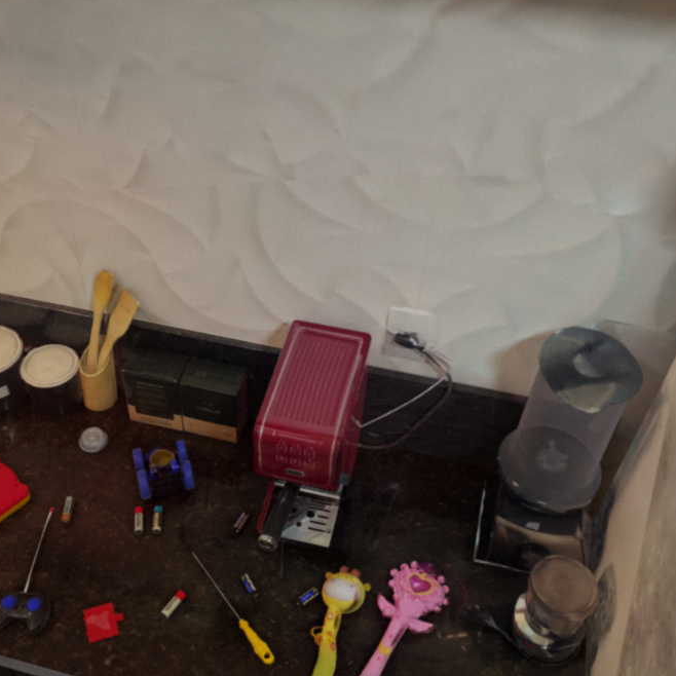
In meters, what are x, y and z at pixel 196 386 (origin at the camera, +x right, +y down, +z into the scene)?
(-0.257, 0.089, 1.530)

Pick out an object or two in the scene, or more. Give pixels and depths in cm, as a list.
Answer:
- red coffee machine [316,414]: 128.5 cm
- bamboo utensil holder [94,391]: 160.7 cm
- pink heart wand toy [413,586]: 140.2 cm
- blender jug lid [570,354]: 128.4 cm

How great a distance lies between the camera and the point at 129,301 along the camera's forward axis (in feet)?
4.922

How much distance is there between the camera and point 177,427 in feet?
5.343

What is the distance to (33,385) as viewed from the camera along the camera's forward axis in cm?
155.5

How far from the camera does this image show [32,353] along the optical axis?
1607 mm

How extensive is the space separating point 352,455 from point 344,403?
230 mm

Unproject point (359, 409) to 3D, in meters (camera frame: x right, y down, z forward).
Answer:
(0.034, 0.121, 1.440)

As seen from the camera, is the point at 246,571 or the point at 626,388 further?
the point at 246,571

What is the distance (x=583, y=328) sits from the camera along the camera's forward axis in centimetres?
132.6

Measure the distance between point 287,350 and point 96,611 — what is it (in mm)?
527

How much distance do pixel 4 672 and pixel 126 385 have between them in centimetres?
53.4

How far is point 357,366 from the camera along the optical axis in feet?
4.471

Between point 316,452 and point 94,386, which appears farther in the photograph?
point 94,386

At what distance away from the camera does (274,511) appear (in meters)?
1.302

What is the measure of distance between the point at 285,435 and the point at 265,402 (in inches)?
2.62

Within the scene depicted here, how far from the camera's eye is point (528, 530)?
1407 millimetres

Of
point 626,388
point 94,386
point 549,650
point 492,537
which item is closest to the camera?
point 626,388
